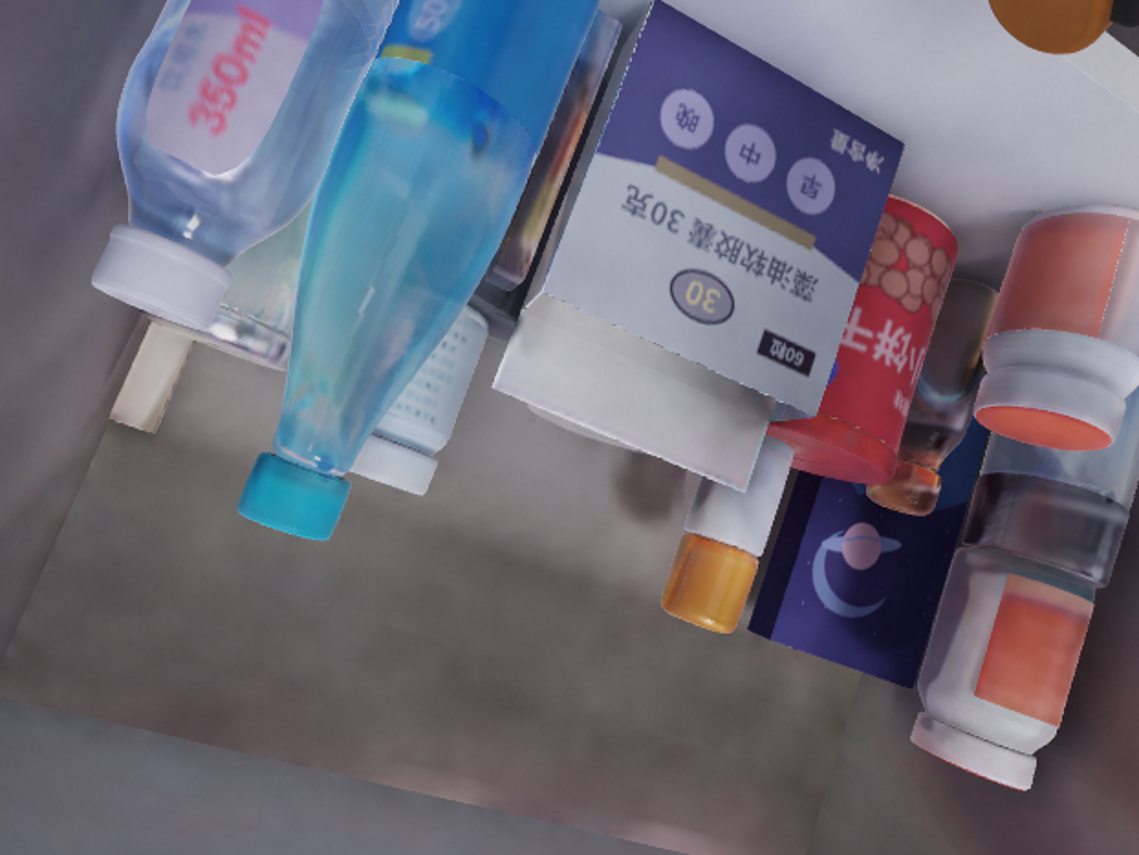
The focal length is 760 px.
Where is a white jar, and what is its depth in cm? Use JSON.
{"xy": [998, 628], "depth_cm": 34.2}
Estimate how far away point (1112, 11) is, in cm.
8.7
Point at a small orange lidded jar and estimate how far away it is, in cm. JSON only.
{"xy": [1088, 277], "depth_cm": 30.0}
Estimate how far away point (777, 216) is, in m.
0.296
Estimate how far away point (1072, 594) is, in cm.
34.0
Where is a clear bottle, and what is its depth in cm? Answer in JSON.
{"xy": [249, 13], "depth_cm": 20.3}
